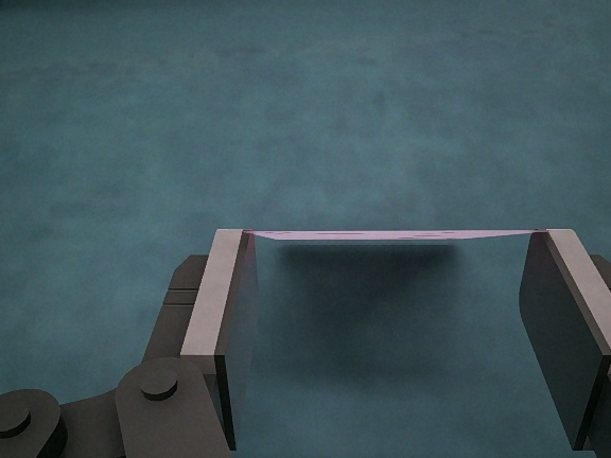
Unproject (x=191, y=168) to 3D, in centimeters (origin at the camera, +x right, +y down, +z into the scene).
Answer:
(-3.8, -2.1, 21.9)

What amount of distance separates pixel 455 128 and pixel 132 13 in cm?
13.8

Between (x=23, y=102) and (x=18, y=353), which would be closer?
(x=18, y=353)

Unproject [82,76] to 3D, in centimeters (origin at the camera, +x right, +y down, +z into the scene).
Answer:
(-8.3, -5.7, 24.3)

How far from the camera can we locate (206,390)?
8.9 centimetres

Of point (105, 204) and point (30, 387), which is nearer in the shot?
point (30, 387)

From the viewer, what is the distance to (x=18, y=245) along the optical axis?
0.20 metres

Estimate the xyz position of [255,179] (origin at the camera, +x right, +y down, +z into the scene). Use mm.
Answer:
(-17, -16, 215)

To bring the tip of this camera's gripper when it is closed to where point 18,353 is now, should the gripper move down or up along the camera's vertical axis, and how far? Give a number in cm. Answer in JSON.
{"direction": "down", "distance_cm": 2.6}

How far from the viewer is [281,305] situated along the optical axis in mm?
190

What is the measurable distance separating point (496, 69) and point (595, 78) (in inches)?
1.44

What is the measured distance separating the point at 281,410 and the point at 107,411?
87mm

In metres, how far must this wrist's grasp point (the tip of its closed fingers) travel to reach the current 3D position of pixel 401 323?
0.06

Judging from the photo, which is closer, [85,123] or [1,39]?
[85,123]

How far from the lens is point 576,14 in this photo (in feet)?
0.84

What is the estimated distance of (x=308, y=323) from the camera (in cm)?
18.7

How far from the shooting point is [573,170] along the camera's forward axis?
21.4 centimetres

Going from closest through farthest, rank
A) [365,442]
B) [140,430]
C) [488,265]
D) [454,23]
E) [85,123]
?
[140,430] → [365,442] → [488,265] → [85,123] → [454,23]

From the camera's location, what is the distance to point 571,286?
0.11 meters

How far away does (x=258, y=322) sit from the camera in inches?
7.38

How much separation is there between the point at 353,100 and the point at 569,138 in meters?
0.08

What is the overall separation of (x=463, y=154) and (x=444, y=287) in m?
0.05

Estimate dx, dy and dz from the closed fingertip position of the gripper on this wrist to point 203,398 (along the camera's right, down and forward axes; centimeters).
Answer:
(-3.1, 1.4, -4.2)

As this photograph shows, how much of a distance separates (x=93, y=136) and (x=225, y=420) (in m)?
0.15

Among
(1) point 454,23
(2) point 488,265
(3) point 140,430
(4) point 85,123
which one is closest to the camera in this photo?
(3) point 140,430

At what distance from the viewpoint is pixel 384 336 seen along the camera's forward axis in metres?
0.18

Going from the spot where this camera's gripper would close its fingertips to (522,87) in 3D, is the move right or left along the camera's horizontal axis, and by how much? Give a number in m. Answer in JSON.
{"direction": "right", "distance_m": 0.063}
